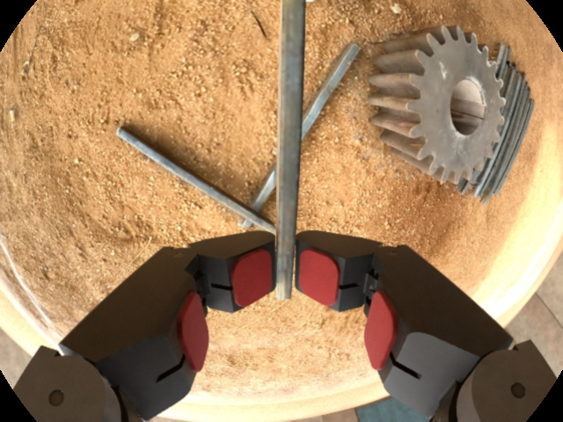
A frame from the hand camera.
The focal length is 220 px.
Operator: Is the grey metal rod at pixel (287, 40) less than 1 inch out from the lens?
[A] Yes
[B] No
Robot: B
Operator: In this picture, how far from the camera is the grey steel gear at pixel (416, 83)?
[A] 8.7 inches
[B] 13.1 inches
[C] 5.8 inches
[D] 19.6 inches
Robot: C
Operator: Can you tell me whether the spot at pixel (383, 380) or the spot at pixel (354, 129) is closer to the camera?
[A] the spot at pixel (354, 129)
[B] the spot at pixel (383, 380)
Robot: B
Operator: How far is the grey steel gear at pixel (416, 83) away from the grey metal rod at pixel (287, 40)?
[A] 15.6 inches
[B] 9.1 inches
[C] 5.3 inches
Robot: C
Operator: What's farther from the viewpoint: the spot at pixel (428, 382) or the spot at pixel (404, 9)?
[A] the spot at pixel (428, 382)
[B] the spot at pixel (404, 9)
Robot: B
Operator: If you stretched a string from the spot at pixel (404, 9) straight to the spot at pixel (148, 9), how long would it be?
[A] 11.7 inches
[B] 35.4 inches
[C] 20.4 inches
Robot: A
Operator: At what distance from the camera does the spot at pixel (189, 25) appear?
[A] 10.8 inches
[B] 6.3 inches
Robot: B
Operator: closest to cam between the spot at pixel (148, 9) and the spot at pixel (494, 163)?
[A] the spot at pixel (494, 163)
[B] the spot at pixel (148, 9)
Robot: B
